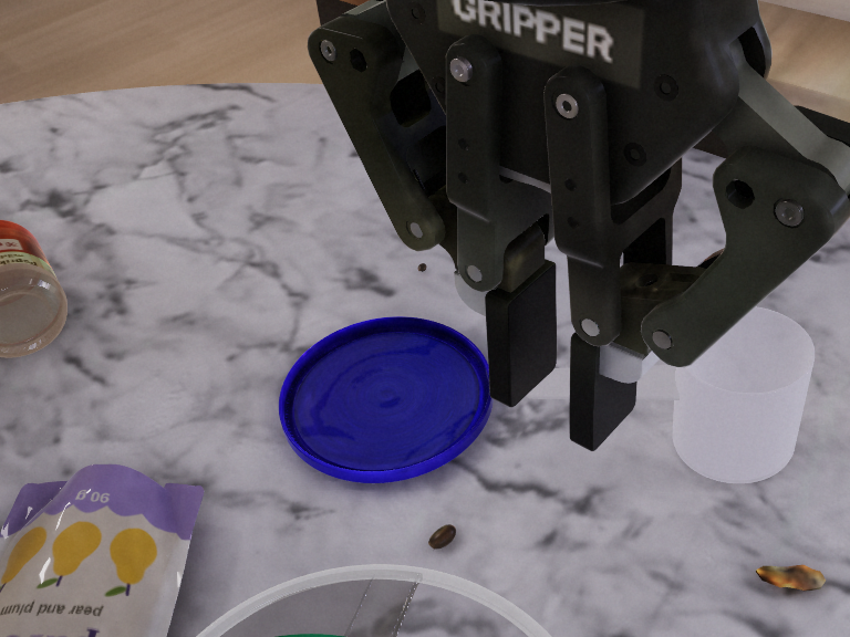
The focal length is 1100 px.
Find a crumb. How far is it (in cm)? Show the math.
Position in the image: (775, 577)
Endpoints: (760, 578), (824, 578)
Size in the image = 824 − 760 = 64 px
True size ≈ 2.1 cm
Distance from the camera = focal length × true size / size in the image = 1100 × 2.1 / 64 = 36.1 cm
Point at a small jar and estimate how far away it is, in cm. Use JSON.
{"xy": [29, 302], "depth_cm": 47.6}
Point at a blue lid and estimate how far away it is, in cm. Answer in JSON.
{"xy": [383, 387], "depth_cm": 45.2}
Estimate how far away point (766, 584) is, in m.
0.373
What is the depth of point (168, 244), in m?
0.543
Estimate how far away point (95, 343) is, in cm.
49.4
